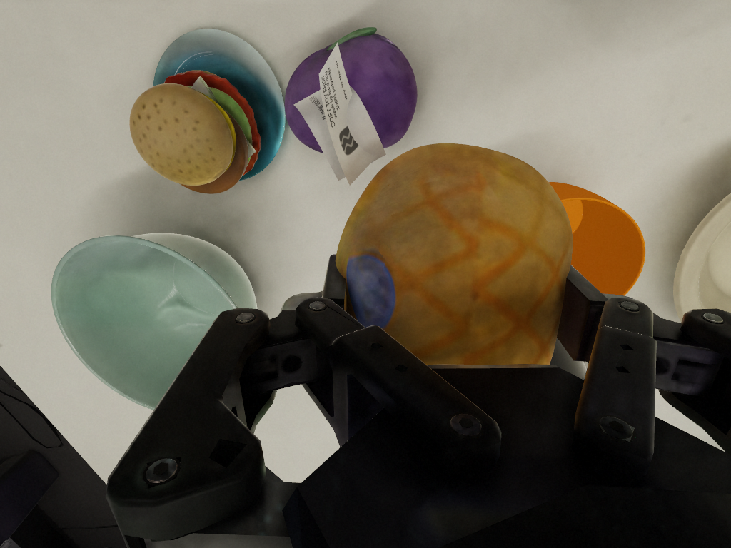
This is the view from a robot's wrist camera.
What is the projected distance from the fingertips to the toy hamburger near (x=180, y=140) along the approach direction? Answer in a sentence.

In the pointing direction, the distance still to close between the jaws and the toy hamburger near (x=180, y=140) is 12.8 cm.

How far left or right of the fingertips is the toy hamburger near (x=180, y=140)? Answer in a sentence.

In the left-right direction, the toy hamburger near (x=180, y=140) is displaced from the claw by 14.4 cm left.

Give the vertical distance between the gripper's pointing direction and the toy hamburger near (x=180, y=140) in the hand-mounted camera view. Answer in a sentence.

In the gripper's frame, the toy hamburger near (x=180, y=140) sits relative to its pointing line, up or down, at 3.1 cm up.

